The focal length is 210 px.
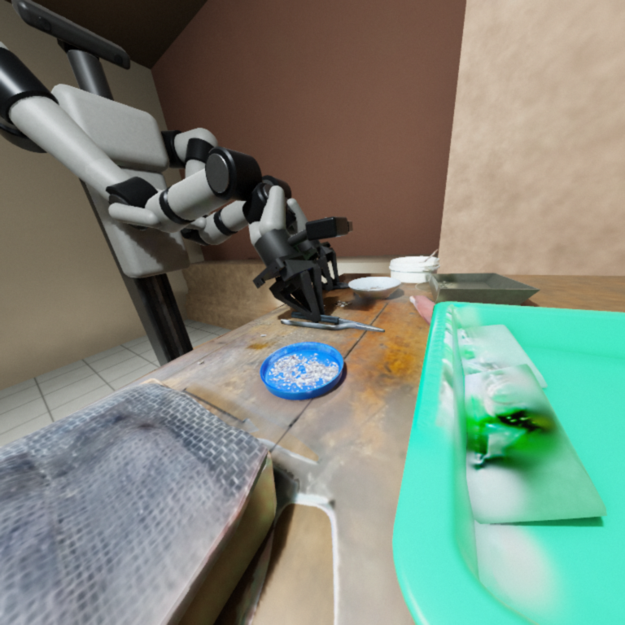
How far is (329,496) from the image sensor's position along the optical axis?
11.2cm

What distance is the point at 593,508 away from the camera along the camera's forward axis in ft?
0.280

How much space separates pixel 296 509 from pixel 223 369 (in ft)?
0.522

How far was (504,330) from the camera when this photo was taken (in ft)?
0.684

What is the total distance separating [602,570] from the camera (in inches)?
3.10

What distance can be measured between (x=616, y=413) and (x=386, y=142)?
70.79 inches

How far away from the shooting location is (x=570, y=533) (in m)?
0.089

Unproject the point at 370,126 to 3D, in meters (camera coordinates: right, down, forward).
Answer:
(0.401, -1.281, 1.436)

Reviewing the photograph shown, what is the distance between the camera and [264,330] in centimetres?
31.9

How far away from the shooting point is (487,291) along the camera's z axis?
0.984 ft

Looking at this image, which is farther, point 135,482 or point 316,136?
point 316,136

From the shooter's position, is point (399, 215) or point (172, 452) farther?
point (399, 215)

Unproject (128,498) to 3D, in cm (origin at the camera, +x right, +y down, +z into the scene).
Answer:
(-7.4, 7.5, 8.4)

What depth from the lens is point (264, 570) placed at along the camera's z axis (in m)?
0.090

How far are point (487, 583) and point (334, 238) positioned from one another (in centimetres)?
194.8

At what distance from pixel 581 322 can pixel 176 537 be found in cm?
32.2

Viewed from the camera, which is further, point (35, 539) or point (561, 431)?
point (561, 431)
